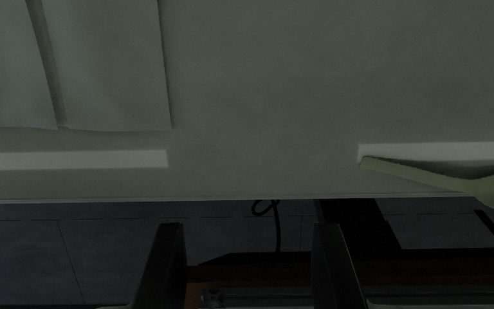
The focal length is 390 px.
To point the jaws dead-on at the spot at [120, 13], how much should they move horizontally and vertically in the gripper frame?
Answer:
8.5cm left, then 4.0cm up.
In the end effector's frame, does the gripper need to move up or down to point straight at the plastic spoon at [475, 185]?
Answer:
Down.
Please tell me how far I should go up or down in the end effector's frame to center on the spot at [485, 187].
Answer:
9.8cm down.
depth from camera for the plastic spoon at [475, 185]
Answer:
31.7cm.
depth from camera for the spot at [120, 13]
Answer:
25.7cm.
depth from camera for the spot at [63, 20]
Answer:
25.8cm.
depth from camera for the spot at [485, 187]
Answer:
32.3cm.
